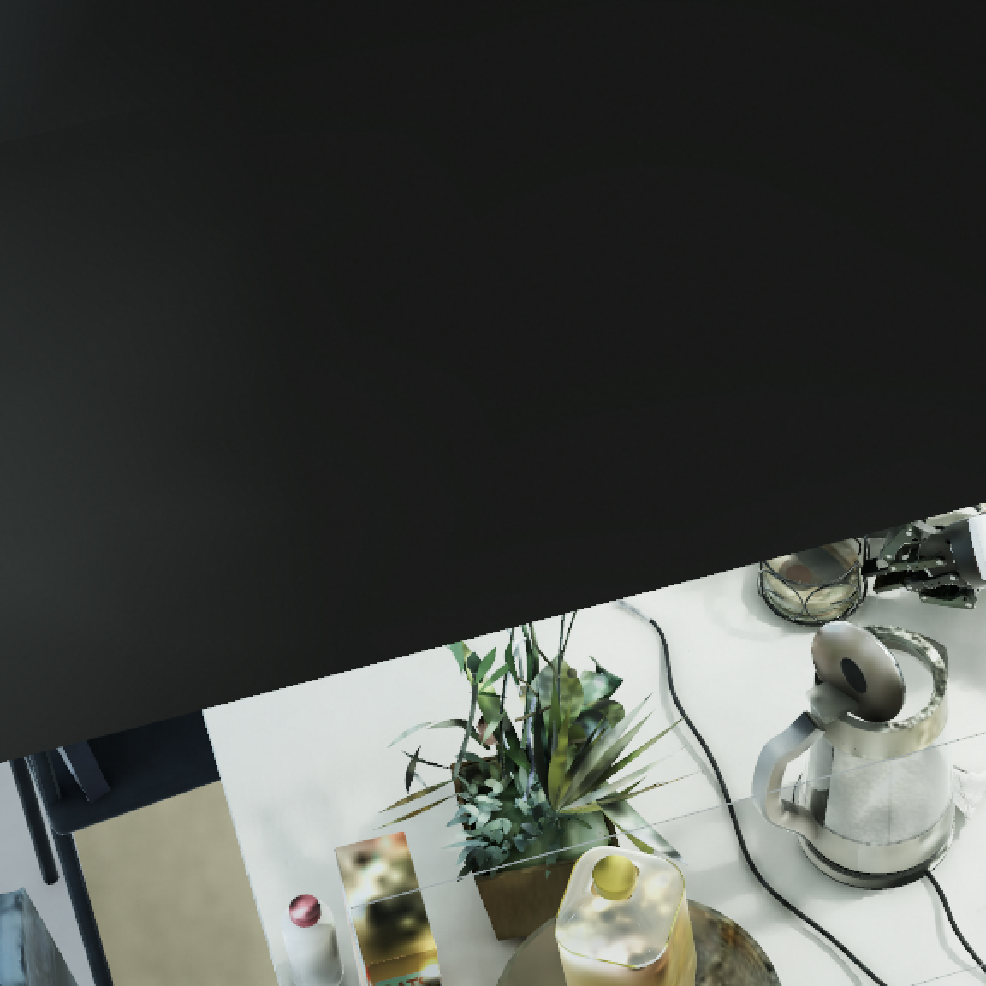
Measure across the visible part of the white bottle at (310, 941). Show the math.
Real span ~ 4.9 cm
Edges: (285, 946), (337, 936)
Span in pixels = sqrt((337 - 285)**2 + (946 - 936)**2) = 53 px
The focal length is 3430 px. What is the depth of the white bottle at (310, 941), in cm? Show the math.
Depth = focal length * real span / span in pixels = 3430 * 4.9 / 53 = 317.1 cm
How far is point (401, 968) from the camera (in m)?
3.086
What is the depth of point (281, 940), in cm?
334.2
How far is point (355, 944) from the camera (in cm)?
318.3
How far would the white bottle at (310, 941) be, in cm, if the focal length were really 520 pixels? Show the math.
Depth = focal length * real span / span in pixels = 520 * 4.9 / 53 = 48.1 cm
